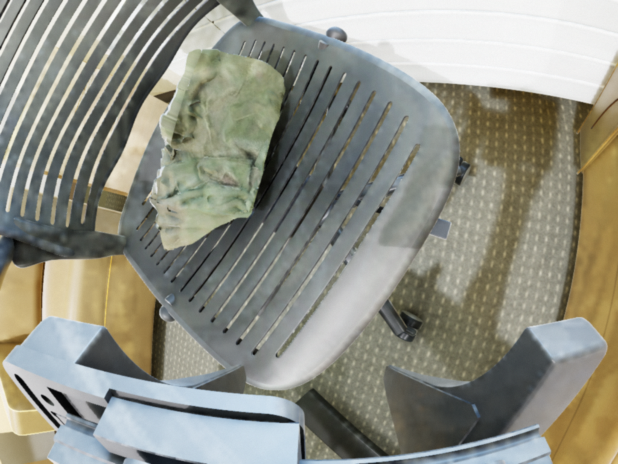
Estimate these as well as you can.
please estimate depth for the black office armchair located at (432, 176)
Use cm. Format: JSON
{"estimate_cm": 27.8}
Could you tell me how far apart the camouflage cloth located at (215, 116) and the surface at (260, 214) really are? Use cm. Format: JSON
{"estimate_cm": 13.4}
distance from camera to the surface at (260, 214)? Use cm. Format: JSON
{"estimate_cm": 39.0}
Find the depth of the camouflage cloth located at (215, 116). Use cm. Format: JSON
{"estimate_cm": 33.9}
